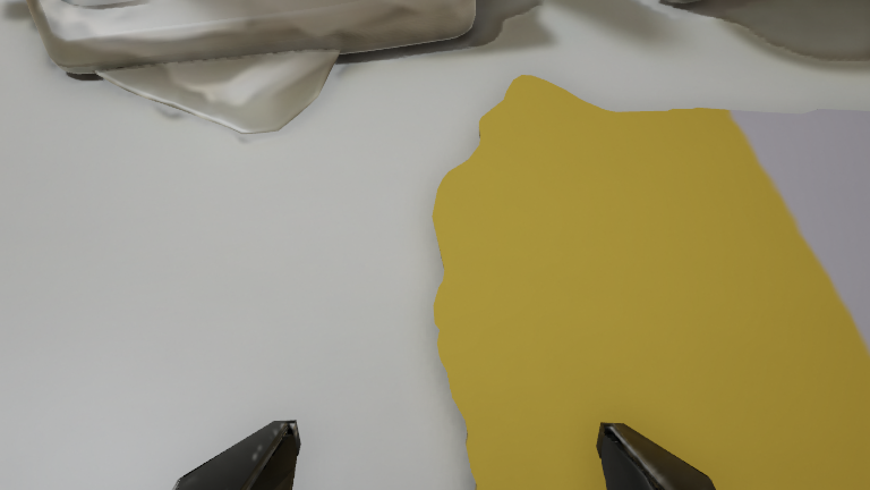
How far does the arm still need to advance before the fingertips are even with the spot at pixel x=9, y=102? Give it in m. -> 0.117
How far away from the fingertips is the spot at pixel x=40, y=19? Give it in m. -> 0.189
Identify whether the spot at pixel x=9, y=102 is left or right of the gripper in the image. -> left
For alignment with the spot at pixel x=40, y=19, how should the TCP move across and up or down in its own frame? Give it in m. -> left: 0.127; up: 0.055
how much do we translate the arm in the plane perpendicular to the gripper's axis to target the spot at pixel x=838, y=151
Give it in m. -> right: 0.116; up: 0.021
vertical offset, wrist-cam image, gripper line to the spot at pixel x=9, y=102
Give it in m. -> up: 0.031
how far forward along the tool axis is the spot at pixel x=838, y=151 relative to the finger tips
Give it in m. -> 0.098
